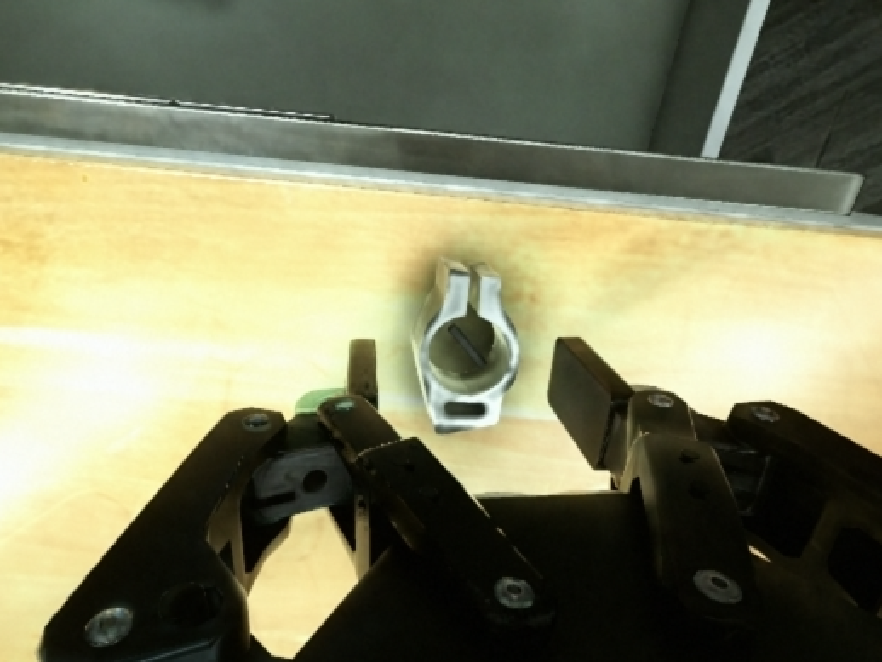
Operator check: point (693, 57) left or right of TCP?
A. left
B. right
B.
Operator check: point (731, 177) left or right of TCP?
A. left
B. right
B.
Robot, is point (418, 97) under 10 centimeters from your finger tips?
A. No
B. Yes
A.
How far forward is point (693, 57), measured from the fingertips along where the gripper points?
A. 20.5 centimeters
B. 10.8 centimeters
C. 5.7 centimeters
A.
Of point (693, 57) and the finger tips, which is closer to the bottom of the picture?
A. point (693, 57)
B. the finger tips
B.
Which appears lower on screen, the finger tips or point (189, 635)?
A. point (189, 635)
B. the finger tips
A.
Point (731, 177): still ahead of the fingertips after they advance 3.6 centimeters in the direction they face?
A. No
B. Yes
B.
